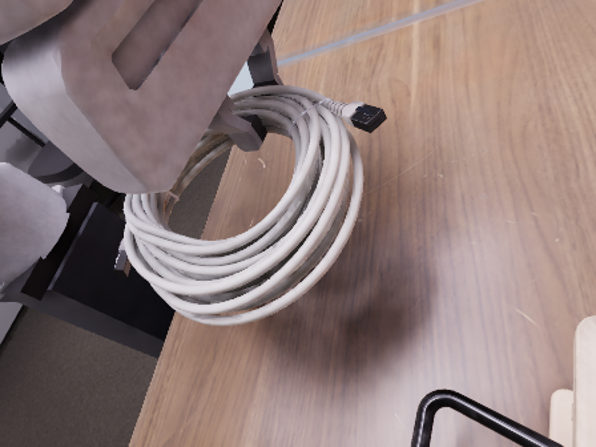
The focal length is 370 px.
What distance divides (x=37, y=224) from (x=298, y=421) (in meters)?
0.425

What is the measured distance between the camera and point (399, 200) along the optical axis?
12.26 inches

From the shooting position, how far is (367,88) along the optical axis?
41.3cm

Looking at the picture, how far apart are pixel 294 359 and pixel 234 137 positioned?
16.3cm

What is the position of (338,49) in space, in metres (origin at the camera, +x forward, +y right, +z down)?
(0.483, 0.051, -0.219)

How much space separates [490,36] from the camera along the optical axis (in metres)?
0.374

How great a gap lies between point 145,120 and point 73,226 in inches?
17.22

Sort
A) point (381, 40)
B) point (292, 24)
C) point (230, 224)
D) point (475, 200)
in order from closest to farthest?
point (475, 200) → point (230, 224) → point (381, 40) → point (292, 24)

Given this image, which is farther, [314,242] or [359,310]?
[359,310]

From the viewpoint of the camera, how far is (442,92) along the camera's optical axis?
360mm

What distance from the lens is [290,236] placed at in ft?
0.570

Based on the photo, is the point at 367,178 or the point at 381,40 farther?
the point at 381,40

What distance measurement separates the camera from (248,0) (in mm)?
212

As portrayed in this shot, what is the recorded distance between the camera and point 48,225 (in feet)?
1.587

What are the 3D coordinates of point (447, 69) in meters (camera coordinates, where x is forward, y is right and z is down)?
(0.374, 0.147, -0.150)

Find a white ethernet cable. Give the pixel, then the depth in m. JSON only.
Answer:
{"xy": [244, 270], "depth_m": 0.177}

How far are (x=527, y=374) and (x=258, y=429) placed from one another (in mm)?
172

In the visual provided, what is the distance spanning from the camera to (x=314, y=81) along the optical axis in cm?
46.6
